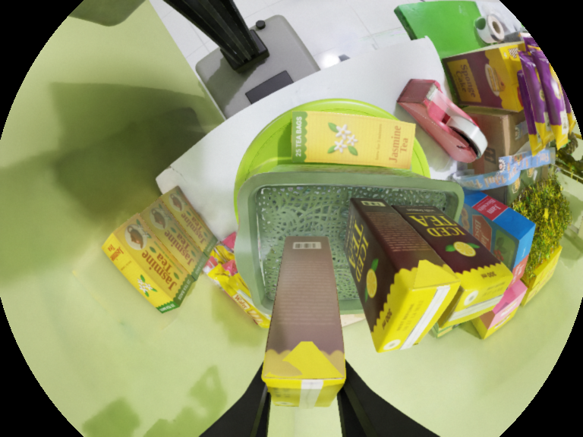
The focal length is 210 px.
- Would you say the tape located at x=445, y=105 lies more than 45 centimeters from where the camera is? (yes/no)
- No.
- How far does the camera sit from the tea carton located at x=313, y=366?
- Roughly 7.5 centimeters.
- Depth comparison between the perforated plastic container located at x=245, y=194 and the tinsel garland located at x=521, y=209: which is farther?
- The tinsel garland.
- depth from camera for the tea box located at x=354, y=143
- Roughly 20.1 centimeters.
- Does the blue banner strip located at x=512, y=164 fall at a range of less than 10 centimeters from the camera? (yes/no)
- No.
